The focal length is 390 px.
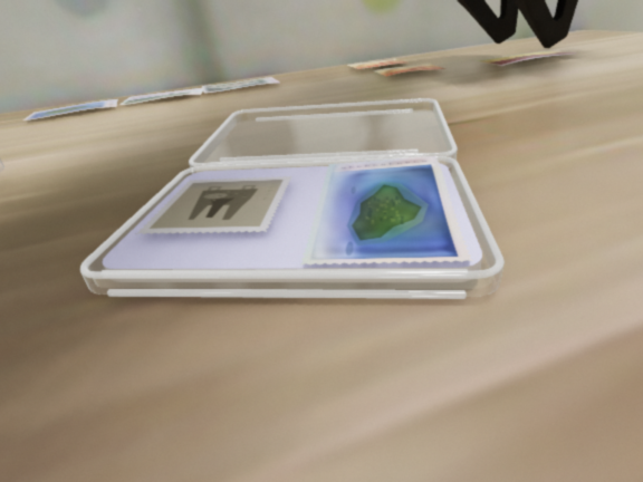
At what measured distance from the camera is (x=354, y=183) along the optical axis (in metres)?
0.101

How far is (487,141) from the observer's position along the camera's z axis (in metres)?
0.139

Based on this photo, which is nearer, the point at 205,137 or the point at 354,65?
the point at 205,137

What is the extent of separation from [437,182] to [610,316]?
0.150 feet

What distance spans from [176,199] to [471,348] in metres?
0.077

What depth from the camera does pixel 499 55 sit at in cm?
29.6

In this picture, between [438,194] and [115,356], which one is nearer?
[115,356]

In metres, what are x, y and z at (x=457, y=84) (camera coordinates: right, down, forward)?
(0.077, -0.089, 0.222)

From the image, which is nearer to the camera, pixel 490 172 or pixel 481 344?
pixel 481 344

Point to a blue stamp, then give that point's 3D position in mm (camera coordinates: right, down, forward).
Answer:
(384, 194), at (15, -11, 94)

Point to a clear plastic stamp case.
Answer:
(313,126)

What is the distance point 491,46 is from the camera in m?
0.340

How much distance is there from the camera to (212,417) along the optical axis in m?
0.054

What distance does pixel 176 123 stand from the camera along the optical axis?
0.659ft

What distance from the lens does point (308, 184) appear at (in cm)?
10.6

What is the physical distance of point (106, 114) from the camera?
235 millimetres

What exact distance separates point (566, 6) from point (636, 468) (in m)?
0.268

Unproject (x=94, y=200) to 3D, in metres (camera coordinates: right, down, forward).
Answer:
(-0.071, -0.013, 0.124)

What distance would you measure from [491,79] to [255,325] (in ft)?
0.714

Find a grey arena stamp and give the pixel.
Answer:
(226,87)

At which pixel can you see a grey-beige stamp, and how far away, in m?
(221, 206), 0.095 m
